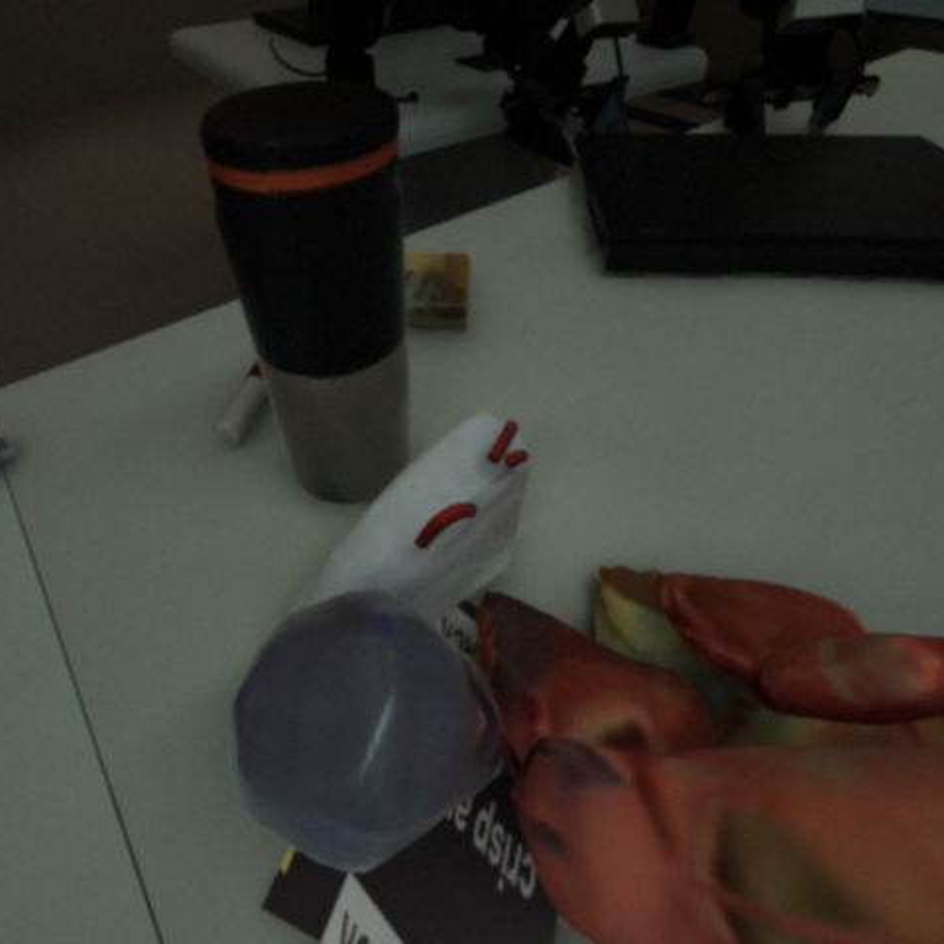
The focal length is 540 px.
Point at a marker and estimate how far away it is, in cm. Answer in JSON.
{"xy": [240, 410], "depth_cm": 32.5}
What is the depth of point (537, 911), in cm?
17.9
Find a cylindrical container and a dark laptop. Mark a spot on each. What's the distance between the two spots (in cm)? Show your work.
Cylindrical container: pixel (335, 290), depth ≈ 19.6 cm
Dark laptop: pixel (724, 219), depth ≈ 44.2 cm
Gap across the image ≈ 31.6 cm
Depth gap = 44.2 - 19.6 = 24.6 cm
Total distance = √(gap across the image² + depth gap²) = √(31.6² + 24.6²) = 40.0 cm
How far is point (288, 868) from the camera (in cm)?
18.8
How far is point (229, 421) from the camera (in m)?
0.317
